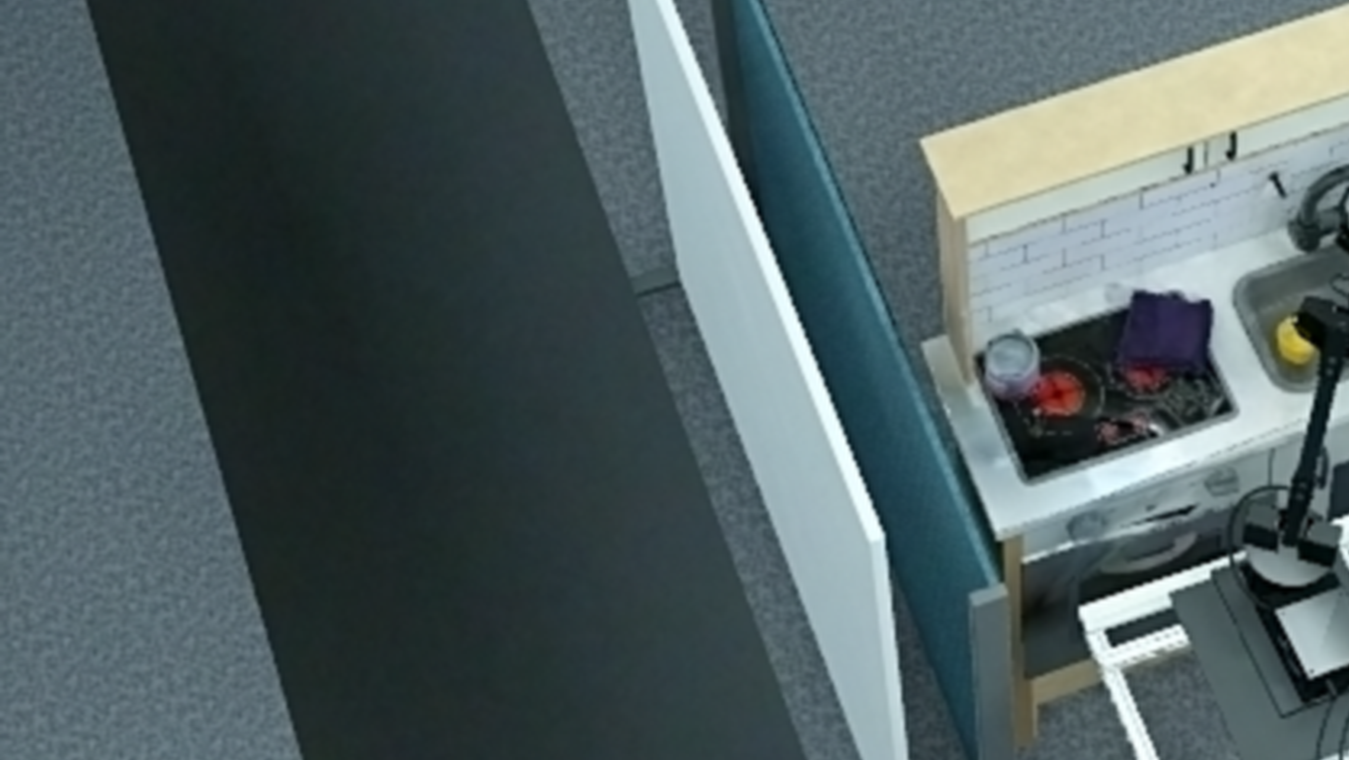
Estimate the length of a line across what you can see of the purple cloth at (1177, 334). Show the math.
Physical size ≈ 10.4 cm
Edge pixels: (1124, 326), (1210, 339)
Size in pixels = √((1210 - 1124)² + (339 - 326)²) = 87 px
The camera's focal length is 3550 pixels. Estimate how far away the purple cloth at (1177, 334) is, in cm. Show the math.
Distance = focal length × physical size / size in pixels = 3550 × 10.4 / 87 = 424.4 cm
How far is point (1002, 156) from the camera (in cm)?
390.0
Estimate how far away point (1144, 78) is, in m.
3.952
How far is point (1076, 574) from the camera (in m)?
4.295
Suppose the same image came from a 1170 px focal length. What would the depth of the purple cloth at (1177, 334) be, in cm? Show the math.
Distance = focal length × physical size / size in pixels = 1170 × 10.4 / 87 = 139.9 cm
